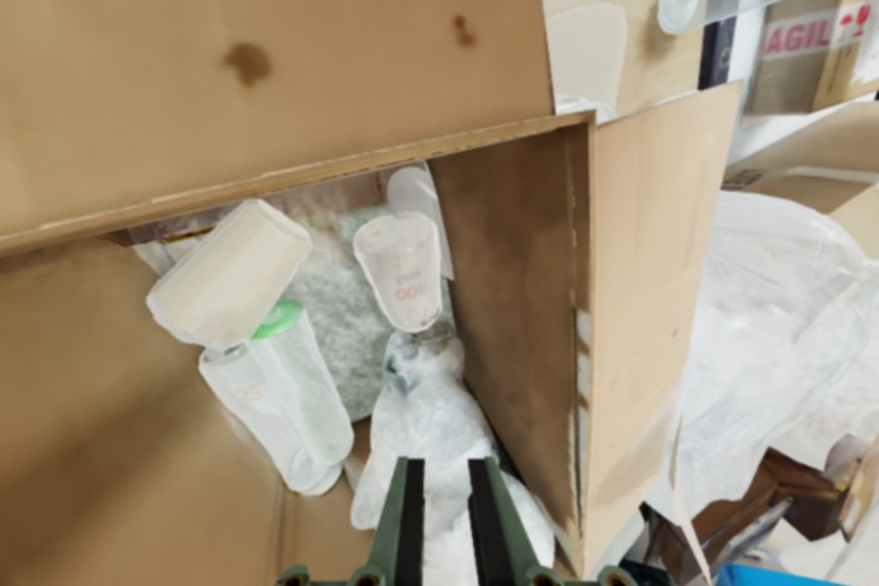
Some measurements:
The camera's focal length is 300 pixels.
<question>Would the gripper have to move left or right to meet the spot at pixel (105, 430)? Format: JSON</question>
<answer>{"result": "left"}</answer>
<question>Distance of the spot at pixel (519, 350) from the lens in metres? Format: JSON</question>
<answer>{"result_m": 0.236}</answer>
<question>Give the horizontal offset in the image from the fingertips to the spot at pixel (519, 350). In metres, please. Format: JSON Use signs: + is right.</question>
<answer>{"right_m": 0.062}</answer>
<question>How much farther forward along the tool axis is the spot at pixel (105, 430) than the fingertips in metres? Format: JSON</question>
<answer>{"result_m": 0.053}</answer>
